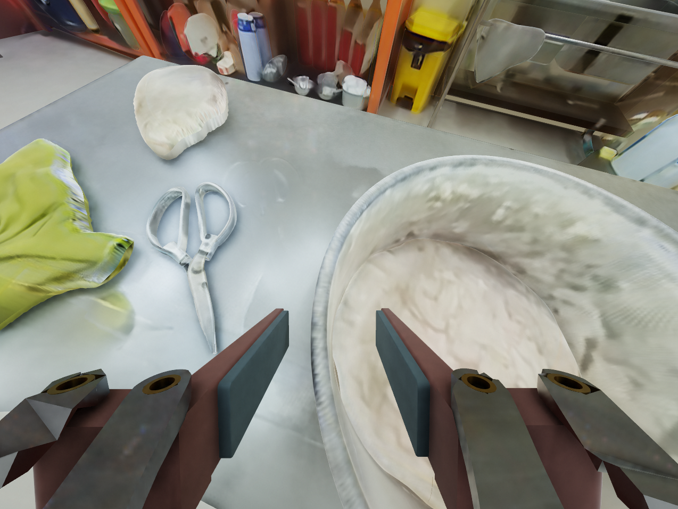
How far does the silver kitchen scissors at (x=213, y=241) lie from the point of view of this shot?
232 millimeters
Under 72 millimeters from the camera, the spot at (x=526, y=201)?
No
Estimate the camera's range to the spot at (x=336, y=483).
66 millimeters
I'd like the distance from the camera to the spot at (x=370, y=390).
149 millimeters
